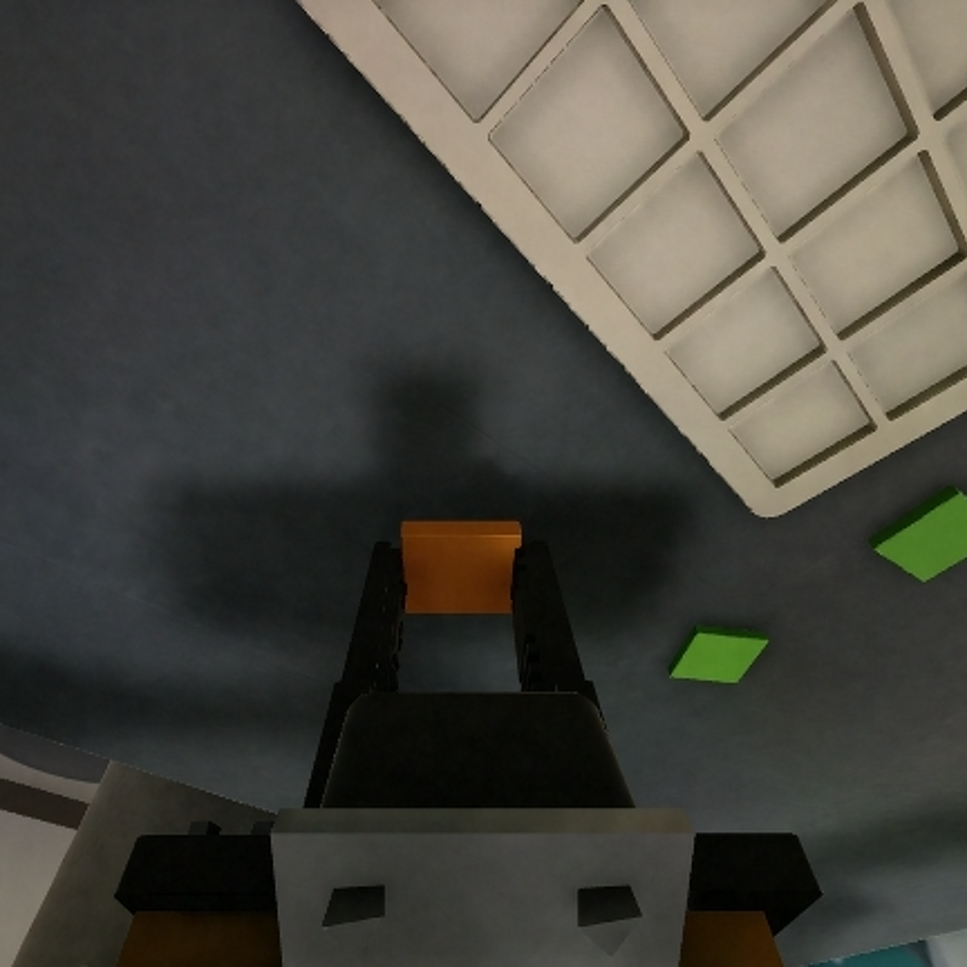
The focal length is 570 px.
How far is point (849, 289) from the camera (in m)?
0.126
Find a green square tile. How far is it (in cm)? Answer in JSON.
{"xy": [907, 547], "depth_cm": 17.1}
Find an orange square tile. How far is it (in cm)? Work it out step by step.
Location: (430, 558)
Edges: (402, 567), (512, 567)
Apparent size = 512 − 402 = 110 px
Physical size ≈ 2.5 cm
Depth = focal length × physical size / apparent size = 570 × 2.5 / 110 = 13.0 cm
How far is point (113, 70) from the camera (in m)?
0.107
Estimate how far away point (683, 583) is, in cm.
18.9
